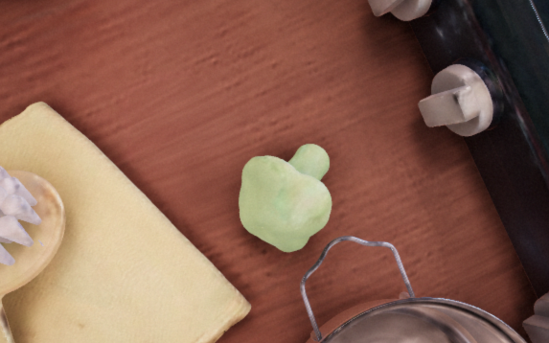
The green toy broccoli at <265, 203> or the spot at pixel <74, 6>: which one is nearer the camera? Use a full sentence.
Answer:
Between the green toy broccoli at <265, 203> and the spot at pixel <74, 6>, the lens is nearest to the green toy broccoli at <265, 203>.
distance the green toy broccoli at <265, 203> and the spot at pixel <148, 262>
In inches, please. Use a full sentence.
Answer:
The 3D distance between the green toy broccoli at <265, 203> and the spot at pixel <148, 262> comes to 1.9 inches.
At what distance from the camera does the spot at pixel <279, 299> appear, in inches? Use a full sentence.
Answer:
In this image, the depth of the spot at pixel <279, 299> is roughly 6.3 inches.
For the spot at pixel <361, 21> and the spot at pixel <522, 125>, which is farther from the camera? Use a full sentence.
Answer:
Of the spot at pixel <361, 21> and the spot at pixel <522, 125>, the one sitting further away is the spot at pixel <361, 21>.
